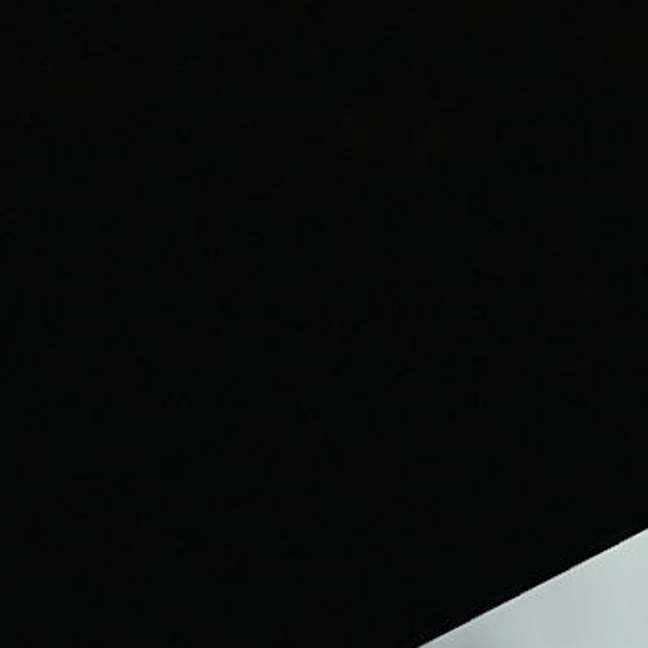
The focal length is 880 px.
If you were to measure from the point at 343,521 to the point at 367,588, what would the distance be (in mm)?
310

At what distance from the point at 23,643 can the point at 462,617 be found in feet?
4.899

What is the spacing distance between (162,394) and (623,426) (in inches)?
67.71

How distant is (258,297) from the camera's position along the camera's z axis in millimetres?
1893

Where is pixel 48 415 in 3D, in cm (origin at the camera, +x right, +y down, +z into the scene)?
(-55.2, 18.3, 172.9)

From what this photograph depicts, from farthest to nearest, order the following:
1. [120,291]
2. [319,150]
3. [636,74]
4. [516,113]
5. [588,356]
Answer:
[588,356], [636,74], [516,113], [319,150], [120,291]

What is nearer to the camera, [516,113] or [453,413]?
[516,113]

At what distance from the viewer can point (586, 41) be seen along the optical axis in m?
2.097

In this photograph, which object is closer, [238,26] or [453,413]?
[238,26]

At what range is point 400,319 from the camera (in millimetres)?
2169

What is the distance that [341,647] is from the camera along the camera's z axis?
264.8cm

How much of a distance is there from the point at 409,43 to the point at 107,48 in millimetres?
663

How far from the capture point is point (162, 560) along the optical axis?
208.5cm

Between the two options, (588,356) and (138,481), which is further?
(588,356)

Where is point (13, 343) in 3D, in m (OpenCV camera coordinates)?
(-0.586, 0.037, 1.616)

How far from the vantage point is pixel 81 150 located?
4.987 feet

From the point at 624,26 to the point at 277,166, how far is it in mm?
987

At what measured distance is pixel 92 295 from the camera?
1.663m

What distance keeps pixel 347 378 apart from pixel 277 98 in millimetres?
750

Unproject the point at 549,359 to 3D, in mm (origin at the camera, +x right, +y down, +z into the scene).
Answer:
(642, 100, 2582)

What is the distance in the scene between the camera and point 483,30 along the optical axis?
191.1cm

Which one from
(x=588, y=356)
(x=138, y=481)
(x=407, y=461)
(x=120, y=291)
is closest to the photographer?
(x=120, y=291)

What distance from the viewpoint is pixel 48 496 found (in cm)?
181.8
